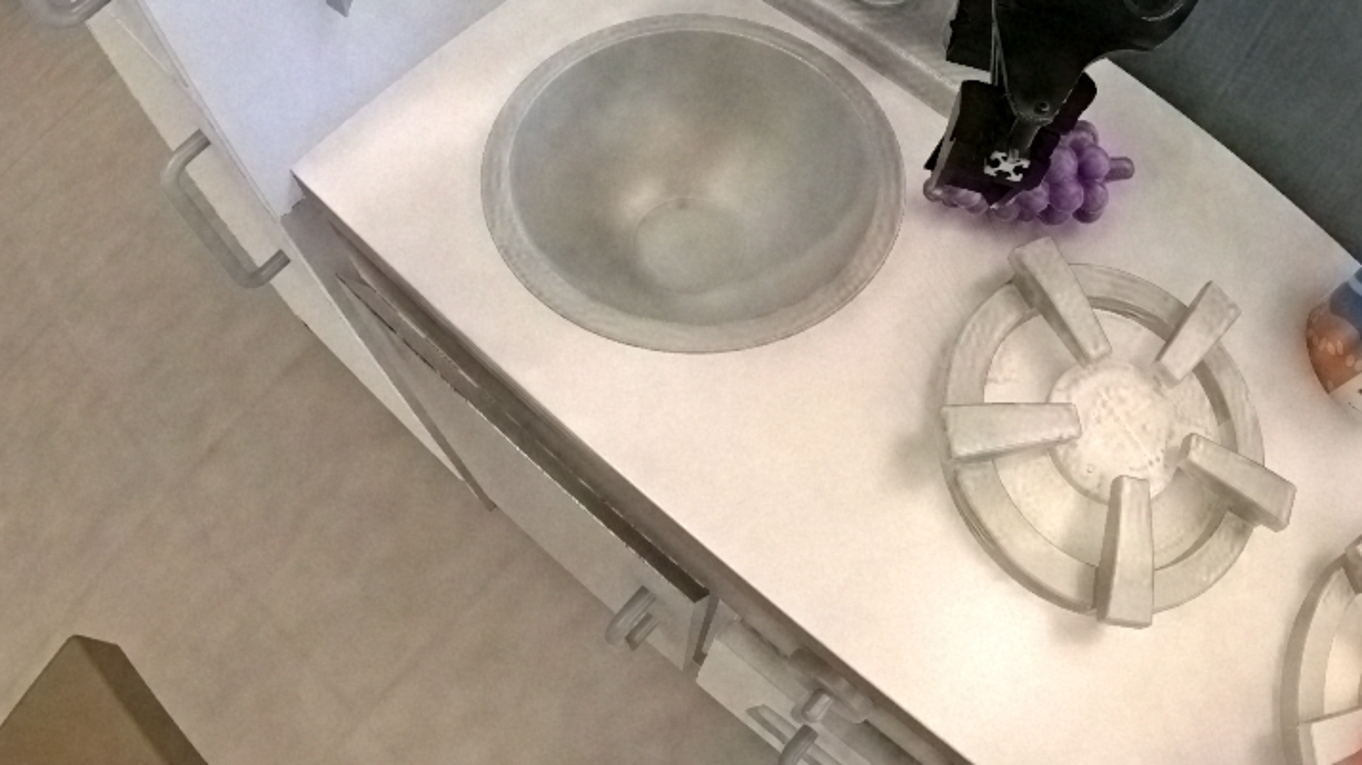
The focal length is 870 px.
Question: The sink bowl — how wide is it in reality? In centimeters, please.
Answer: about 16.1cm

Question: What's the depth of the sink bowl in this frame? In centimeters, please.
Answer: about 37.6cm

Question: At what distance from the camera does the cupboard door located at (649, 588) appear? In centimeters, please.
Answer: about 38.0cm

